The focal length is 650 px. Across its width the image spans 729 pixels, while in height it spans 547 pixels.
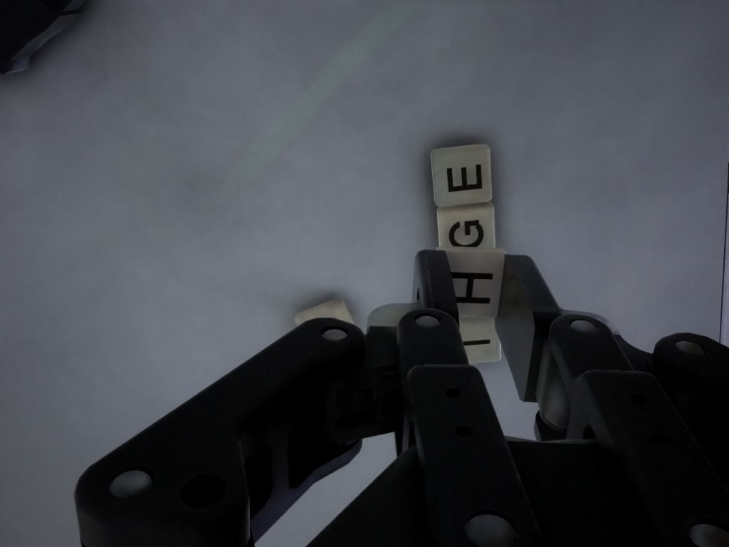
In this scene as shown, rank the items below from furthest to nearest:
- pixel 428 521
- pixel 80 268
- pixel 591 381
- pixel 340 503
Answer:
pixel 340 503 → pixel 80 268 → pixel 591 381 → pixel 428 521

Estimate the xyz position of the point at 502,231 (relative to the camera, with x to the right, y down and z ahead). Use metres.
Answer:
(0.048, -0.014, 0.222)

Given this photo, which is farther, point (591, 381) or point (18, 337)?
point (18, 337)

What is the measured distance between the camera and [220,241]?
0.742ft

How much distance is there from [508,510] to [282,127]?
6.29 inches

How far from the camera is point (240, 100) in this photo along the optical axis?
0.677 feet

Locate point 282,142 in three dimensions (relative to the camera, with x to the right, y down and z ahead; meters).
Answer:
(-0.027, -0.043, 0.212)

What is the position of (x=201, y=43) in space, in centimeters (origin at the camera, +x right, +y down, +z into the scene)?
(-5.1, -7.1, 20.0)

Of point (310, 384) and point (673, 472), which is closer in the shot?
point (673, 472)

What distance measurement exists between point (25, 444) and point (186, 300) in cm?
9.9

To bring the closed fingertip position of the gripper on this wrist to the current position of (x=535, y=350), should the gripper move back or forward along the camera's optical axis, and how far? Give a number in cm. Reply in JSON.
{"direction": "back", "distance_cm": 3.7}

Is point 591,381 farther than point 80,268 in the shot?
No

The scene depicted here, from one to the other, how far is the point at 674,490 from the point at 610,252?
0.156 meters

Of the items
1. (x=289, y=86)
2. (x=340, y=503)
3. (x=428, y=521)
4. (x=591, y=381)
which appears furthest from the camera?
(x=340, y=503)

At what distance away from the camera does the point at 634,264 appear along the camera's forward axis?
226mm

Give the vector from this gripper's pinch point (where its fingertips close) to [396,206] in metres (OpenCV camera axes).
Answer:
(-0.017, -0.028, 0.047)

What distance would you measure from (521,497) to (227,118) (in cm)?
16.5

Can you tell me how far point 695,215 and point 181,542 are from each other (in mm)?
201

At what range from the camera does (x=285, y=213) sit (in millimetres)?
221

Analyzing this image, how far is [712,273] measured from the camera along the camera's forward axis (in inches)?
8.92

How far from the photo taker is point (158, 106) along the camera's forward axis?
20.8cm

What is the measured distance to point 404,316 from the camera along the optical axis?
0.416 ft

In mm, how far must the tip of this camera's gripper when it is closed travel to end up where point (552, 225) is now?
65

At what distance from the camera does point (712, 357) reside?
117mm

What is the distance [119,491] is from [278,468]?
31 mm

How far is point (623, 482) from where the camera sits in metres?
0.085

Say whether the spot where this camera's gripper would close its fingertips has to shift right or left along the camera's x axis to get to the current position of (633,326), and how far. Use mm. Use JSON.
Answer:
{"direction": "right", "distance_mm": 71}
